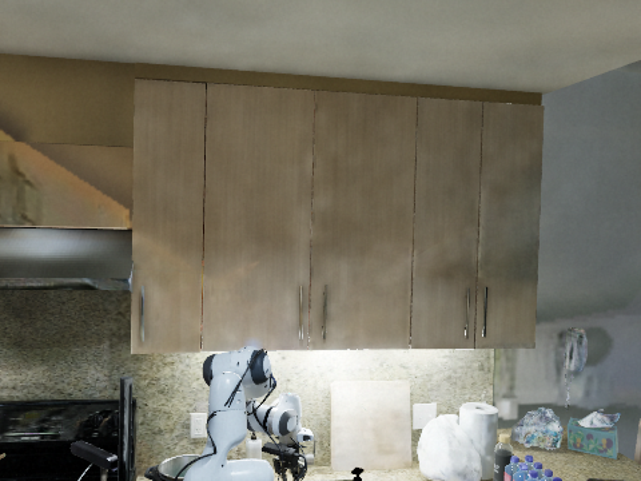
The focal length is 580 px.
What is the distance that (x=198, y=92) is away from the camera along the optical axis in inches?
83.90

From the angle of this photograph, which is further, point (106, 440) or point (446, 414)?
point (446, 414)

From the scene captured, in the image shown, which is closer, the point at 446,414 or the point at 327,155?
the point at 327,155

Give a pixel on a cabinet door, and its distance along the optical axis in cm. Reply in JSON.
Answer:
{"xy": [170, 239], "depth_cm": 213.3}

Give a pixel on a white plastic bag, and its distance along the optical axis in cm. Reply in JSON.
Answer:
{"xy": [436, 452], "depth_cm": 242.9}

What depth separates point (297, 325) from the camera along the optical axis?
2230mm

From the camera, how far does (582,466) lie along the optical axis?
2349 mm

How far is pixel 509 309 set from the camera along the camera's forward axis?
2.384 metres

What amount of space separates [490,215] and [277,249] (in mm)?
871

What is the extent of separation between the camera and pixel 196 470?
1615 millimetres

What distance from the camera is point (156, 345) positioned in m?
2.139

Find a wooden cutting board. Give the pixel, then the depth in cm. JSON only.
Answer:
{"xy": [379, 430], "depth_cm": 257.5}

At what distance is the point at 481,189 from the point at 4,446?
2100 mm

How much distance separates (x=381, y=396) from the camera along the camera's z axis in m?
2.590

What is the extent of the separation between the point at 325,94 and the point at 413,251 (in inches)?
27.48

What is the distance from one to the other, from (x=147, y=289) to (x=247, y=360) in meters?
0.564

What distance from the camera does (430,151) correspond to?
229.8cm

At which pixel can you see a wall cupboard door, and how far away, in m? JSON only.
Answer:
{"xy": [346, 287], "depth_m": 2.259}

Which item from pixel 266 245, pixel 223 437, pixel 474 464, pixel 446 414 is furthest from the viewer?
pixel 446 414

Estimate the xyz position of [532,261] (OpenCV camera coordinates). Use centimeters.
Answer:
(86.5, 8.4, 239.3)

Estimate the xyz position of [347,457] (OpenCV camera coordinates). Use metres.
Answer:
(0.119, 0.942, 2.540)
